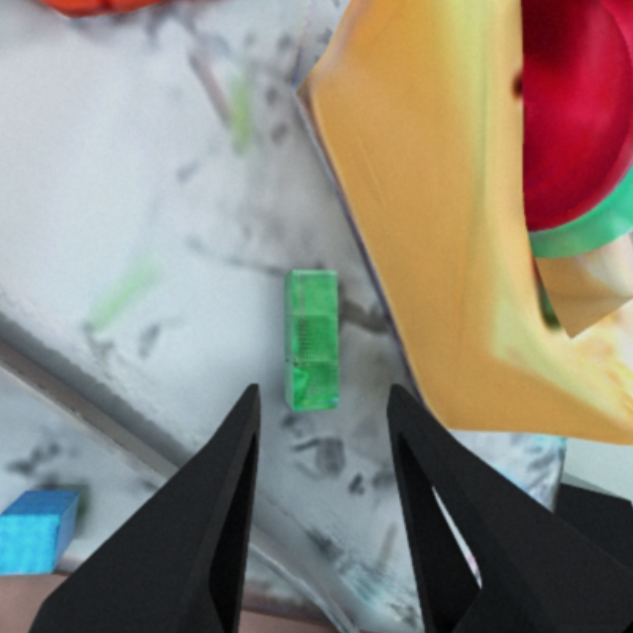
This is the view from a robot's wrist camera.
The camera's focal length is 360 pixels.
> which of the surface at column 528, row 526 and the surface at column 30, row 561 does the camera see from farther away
the surface at column 30, row 561
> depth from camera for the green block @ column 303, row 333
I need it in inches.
6.1 inches
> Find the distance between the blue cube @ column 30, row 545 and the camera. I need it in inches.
5.0 inches
